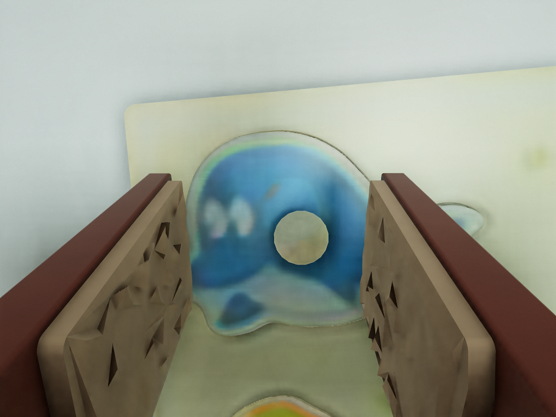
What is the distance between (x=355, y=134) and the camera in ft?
0.338

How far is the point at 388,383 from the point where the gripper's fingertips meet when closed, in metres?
0.028

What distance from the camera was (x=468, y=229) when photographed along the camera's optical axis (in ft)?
0.337

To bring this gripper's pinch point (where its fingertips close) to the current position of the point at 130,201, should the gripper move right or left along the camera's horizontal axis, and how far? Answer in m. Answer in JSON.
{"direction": "left", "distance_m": 0.019}

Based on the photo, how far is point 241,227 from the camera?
0.348 feet

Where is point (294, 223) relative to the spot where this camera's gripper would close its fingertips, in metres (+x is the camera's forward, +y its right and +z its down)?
(0.023, 0.004, -0.002)

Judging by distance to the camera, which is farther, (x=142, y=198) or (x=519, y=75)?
(x=519, y=75)

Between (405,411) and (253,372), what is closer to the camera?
(405,411)

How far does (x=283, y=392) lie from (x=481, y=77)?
91 mm

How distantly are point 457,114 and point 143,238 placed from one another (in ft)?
0.270

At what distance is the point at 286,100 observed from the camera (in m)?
0.103

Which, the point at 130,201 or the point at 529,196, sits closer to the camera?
the point at 130,201

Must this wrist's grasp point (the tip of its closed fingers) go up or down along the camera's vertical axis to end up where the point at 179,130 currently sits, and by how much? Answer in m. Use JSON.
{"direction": "up", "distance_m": 0.025}

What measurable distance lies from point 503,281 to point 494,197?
0.073 meters

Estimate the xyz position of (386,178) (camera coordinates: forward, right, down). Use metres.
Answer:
(0.064, 0.016, -0.004)

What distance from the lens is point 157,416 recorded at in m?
0.112

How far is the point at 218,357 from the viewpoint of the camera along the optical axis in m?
0.110

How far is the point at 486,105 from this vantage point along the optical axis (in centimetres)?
10.1

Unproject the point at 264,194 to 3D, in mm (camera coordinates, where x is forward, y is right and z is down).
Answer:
(105, -3, -3)

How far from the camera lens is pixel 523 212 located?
10.2 cm

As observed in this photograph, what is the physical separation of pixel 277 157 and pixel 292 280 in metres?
0.031

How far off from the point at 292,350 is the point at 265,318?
0.42 inches

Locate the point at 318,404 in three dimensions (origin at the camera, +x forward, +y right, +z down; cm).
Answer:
(10.9, 1.0, 5.0)

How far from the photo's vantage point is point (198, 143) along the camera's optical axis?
105 mm

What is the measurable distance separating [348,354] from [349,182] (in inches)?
1.69
